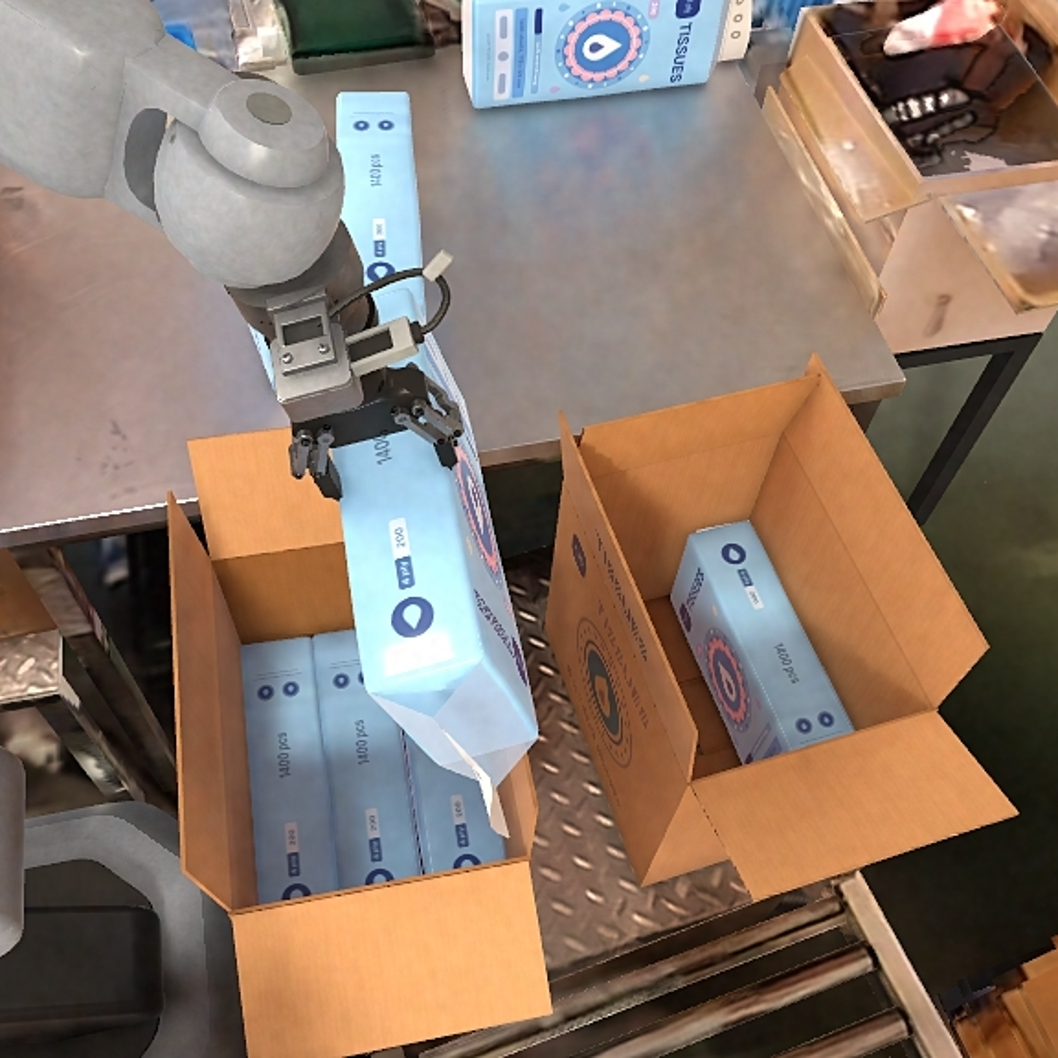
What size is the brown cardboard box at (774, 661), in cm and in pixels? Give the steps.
Physical size: about 47.0 cm
Opposite edges: (689, 402), (844, 872)
Apparent size = sqrt((844 - 689)^2 + (872 - 402)^2) = 495 px
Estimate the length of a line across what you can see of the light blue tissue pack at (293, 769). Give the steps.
Physical size: about 8.0 cm
Opposite edges: (250, 774), (326, 766)
Apparent size = sqrt((326 - 250)^2 + (774 - 766)^2) = 76 px
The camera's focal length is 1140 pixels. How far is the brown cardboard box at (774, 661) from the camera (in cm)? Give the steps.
Depth = focal length * physical size / apparent size = 1140 * 47.0 / 495 = 108.2 cm
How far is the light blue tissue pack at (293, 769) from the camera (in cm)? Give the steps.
Depth = focal length * physical size / apparent size = 1140 * 8.0 / 76 = 120.0 cm
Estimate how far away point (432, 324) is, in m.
0.604
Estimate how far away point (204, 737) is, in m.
0.986
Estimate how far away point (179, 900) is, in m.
1.477
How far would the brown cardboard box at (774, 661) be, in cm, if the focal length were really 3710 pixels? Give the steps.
Depth = focal length * physical size / apparent size = 3710 * 47.0 / 495 = 352.3 cm
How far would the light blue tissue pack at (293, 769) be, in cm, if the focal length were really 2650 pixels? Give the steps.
Depth = focal length * physical size / apparent size = 2650 * 8.0 / 76 = 278.9 cm
